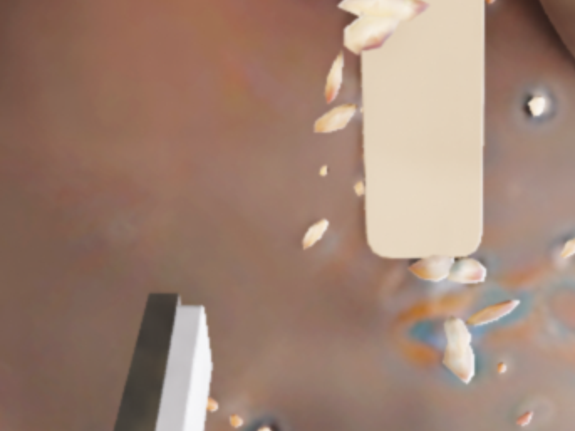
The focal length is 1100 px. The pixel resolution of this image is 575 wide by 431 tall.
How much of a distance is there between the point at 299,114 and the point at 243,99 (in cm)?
1.3

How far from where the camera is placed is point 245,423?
254 mm

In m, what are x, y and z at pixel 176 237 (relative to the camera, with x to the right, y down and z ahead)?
(-0.025, 0.005, 0.253)

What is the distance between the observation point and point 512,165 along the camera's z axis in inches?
9.76

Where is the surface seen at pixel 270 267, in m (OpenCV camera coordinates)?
(-0.004, 0.012, 0.252)

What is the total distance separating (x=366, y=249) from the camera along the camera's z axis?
0.250 metres

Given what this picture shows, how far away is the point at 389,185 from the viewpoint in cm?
24.7

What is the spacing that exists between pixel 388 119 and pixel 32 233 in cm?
8.5

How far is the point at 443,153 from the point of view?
246 mm

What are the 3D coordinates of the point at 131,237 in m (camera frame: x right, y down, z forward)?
(-0.035, 0.005, 0.253)

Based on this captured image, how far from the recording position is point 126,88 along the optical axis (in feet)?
0.828

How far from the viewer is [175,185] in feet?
0.828

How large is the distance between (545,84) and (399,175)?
0.039 meters

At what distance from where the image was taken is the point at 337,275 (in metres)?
0.251

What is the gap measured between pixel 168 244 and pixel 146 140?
0.079 feet

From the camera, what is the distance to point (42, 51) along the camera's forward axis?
0.830 feet

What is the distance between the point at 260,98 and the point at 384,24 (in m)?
0.033

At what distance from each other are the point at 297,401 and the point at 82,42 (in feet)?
0.311
